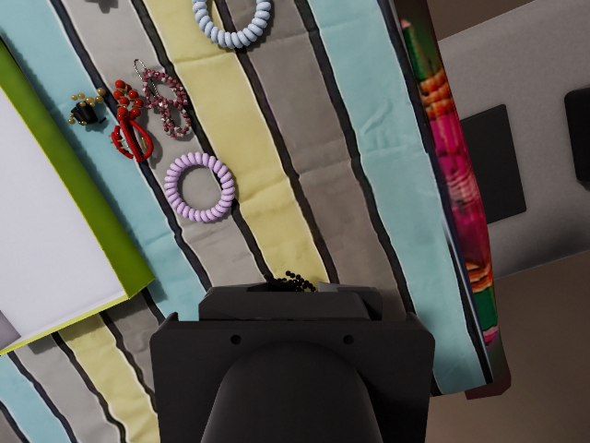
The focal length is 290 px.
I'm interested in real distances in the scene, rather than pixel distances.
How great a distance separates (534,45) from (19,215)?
715 millimetres

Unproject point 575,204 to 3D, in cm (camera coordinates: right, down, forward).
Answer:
(51.4, -3.1, 53.4)

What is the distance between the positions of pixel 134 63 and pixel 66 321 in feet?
0.698

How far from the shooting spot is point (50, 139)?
208mm

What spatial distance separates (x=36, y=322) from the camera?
0.886ft

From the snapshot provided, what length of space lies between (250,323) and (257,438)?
42mm

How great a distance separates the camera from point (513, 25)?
1.537ft

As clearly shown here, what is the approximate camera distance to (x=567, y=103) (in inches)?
19.09

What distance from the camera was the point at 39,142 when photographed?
0.643 ft

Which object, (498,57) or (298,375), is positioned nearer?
(298,375)

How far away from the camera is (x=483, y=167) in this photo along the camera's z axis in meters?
0.517

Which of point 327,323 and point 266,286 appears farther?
point 266,286

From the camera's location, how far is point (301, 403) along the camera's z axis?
0.076 meters

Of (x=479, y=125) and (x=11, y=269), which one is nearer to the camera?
(x=11, y=269)

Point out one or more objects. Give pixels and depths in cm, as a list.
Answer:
- purple spiral hair tie (171, 191): 22.6 cm
- small black gold hair clip (87, 110): 21.2 cm
- red beaded accessory (123, 115): 20.6 cm
- dark beaded accessory (290, 283): 19.7 cm
- pink beaded hair accessory (171, 82): 21.0 cm
- blue spiral hair tie (220, 39): 19.7 cm

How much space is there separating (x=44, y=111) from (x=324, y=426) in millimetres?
278

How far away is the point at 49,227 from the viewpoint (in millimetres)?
245

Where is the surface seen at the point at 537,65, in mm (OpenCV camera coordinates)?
(399, -257, 480)
